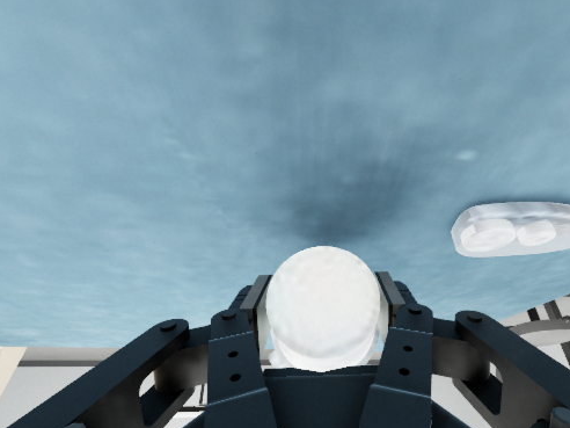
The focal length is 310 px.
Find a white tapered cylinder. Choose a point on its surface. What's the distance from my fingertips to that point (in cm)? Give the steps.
Where the fingertips would meet: at (324, 296), depth ≈ 14.9 cm
White tapered cylinder: at (305, 321), depth ≈ 12.2 cm
Ahead = object depth − fingertip depth = 12.2 − 14.9 = -2.7 cm
Right of the fingertips ≈ -0.7 cm
Down from the fingertips ≈ 0.3 cm
Straight-line distance = √(ahead² + right² + down²) = √((-2.7)² + (-0.7)² + 0.3²) = 2.8 cm
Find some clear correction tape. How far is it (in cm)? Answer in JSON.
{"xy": [545, 225], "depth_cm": 14.2}
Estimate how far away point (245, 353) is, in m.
0.079
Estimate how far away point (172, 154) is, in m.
0.116
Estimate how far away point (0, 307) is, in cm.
24.7
